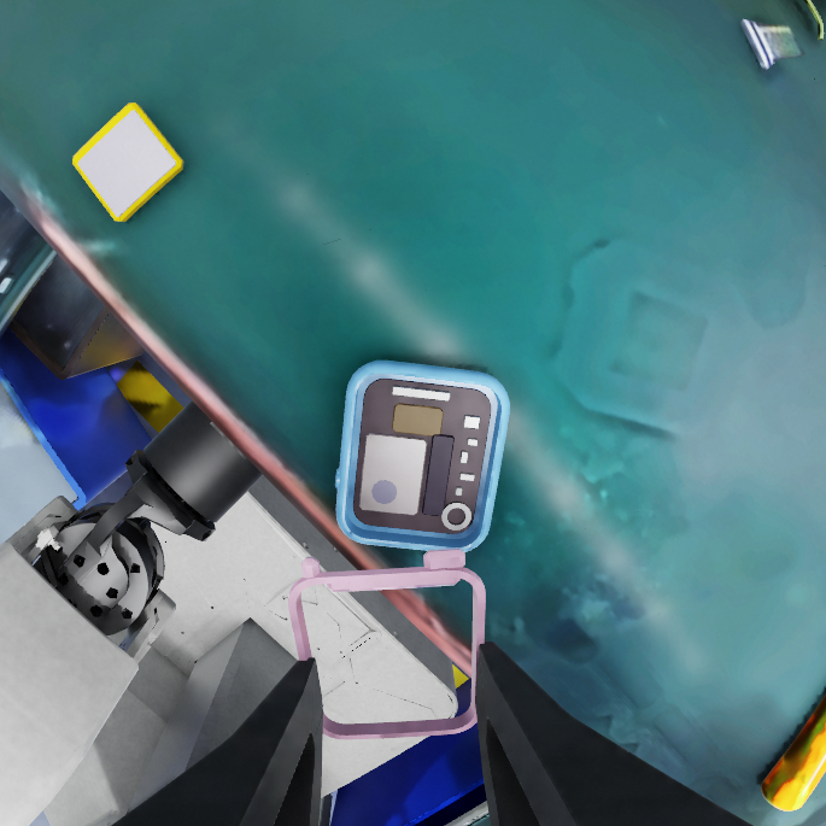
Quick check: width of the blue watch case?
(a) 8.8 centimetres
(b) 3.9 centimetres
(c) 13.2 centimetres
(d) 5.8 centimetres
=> b
